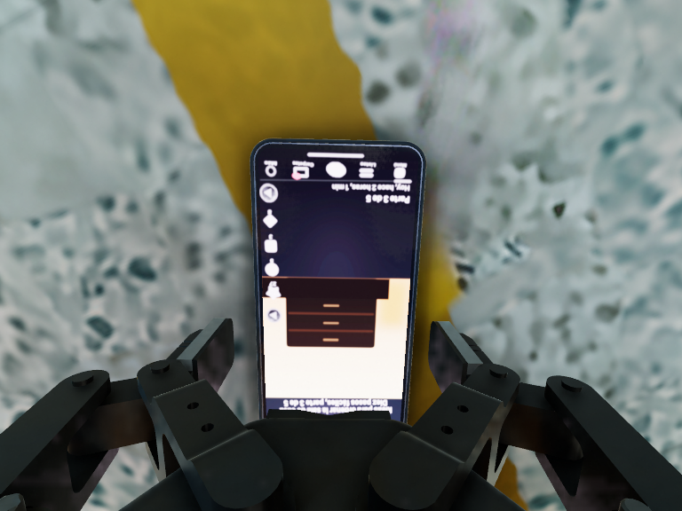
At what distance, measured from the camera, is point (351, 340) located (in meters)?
0.162

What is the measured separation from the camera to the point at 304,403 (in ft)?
0.556

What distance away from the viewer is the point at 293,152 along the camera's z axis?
0.468 ft

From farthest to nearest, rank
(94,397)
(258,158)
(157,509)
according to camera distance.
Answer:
(258,158), (94,397), (157,509)

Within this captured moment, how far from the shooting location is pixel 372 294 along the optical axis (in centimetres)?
15.7

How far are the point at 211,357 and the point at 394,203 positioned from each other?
96 millimetres

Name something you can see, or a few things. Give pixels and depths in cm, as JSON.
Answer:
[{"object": "black smartphone", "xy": [313, 230], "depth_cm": 15.0}]

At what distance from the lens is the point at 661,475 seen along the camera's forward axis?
0.218 feet

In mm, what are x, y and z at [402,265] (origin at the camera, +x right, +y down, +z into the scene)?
(28, 5, 154)

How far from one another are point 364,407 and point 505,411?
3.80 inches

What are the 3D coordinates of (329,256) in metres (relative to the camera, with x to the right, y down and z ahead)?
(-0.005, 0.001, 0.153)

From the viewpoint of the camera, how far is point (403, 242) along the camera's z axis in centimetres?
15.2

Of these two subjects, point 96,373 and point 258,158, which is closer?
point 96,373

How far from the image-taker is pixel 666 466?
6.9 cm

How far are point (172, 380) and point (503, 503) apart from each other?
0.084 metres

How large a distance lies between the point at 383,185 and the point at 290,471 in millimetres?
112

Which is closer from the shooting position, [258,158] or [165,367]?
[165,367]

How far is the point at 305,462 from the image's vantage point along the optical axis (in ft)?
0.226
